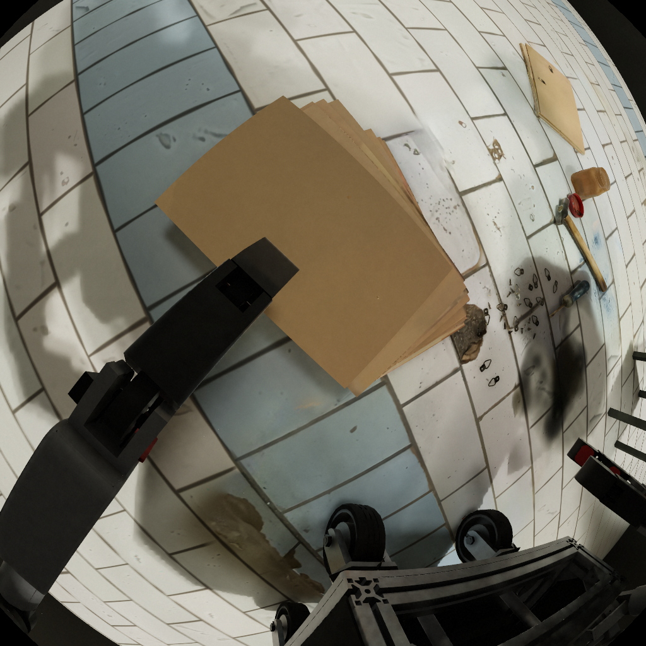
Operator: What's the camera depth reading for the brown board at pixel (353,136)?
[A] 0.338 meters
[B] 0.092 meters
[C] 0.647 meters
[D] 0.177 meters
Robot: [A] 0.338 meters
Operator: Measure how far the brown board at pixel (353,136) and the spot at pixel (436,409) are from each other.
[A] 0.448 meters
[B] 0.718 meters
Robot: [A] 0.448 meters
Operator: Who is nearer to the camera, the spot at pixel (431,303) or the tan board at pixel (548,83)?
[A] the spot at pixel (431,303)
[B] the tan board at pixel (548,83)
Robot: [A] the spot at pixel (431,303)
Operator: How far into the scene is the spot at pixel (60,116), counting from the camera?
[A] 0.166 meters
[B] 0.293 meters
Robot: [B] 0.293 meters
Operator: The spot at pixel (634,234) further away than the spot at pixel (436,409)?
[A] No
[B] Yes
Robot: [B] Yes
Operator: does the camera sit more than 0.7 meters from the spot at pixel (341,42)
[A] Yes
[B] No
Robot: [B] No
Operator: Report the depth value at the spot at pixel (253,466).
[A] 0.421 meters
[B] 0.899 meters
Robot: [A] 0.421 meters
